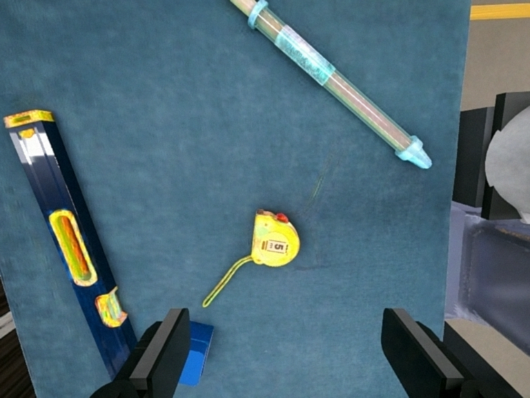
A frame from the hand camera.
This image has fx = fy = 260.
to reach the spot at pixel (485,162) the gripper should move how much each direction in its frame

29.3 cm to the right, 5.8 cm up, 25.0 cm forward

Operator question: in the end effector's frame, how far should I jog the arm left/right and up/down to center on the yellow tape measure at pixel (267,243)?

0.6 cm to the left, 5.0 cm down

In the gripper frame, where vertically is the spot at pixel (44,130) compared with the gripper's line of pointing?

10.0 cm up

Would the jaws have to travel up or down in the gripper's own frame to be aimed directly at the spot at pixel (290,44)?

Up

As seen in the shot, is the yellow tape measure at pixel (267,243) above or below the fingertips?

Above

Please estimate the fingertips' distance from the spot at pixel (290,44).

30.3 cm

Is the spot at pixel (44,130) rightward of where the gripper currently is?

No

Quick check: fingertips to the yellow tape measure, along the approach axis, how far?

22.6 cm

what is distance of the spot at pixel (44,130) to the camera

33.2 cm

